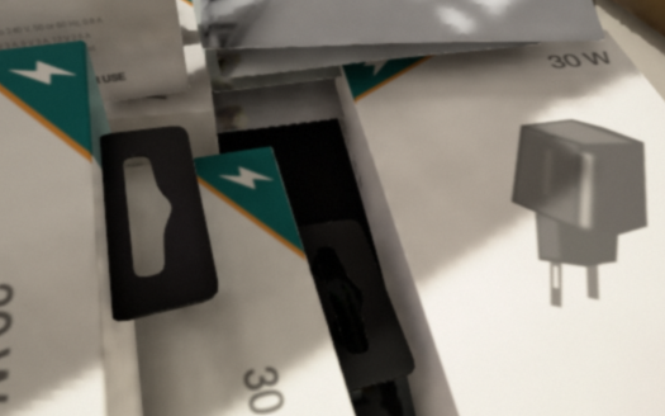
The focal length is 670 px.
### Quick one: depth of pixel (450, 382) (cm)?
14.1 centimeters

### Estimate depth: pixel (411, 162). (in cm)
18.7 centimeters

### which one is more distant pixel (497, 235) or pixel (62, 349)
Pixel (497, 235)

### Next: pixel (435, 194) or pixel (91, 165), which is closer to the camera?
Pixel (91, 165)

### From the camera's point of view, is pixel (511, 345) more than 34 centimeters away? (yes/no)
No

